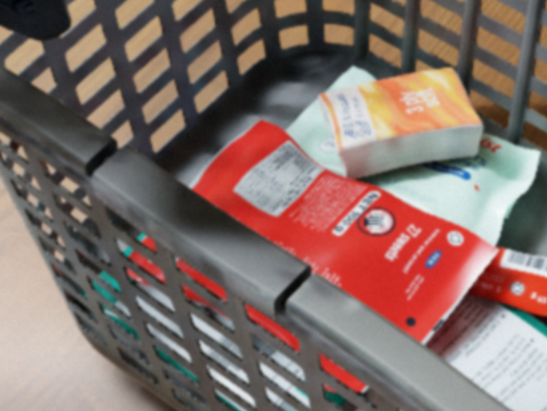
Estimate depth: the red stick sachet seen at (507, 273).
Answer:
80.9 centimeters
What's the depth to point (441, 87)?
Answer:
84.3 centimeters
Depth reading at point (202, 42)?
Answer:
85.6 centimeters
